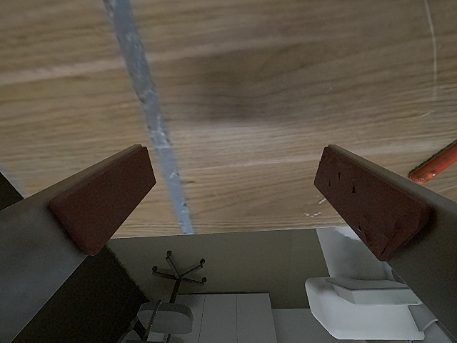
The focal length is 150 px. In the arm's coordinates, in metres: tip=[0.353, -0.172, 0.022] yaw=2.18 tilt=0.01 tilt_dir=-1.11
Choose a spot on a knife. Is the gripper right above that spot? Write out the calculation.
Knife: pixel (422, 178)
Going straight down, the gripper lands at: (233, 128)
Error right in the image ≈ 0.200 m
Error up in the image ≈ -0.051 m
Image right, in the arm's axes = (cos(yaw), sin(yaw)) = (cos(2.18), sin(2.18)) = (-0.572, 0.820)
Image up, in the arm's axes = (-sin(yaw), cos(yaw)) = (-0.820, -0.572)
Move = error right * image right + error up * image up = 0.200 * (-0.572, 0.820) + (-0.051) * (-0.820, -0.572) = (-0.073, 0.193) m
Target = tip + move = (0.353, -0.172) + (-0.073, 0.193) = (0.280, 0.021) m
Length of the move = sqrt((-0.073)^2 + 0.193^2) = 0.206 m
Lined up (within 0.02 m)? 0.206 >= 0.02, so no
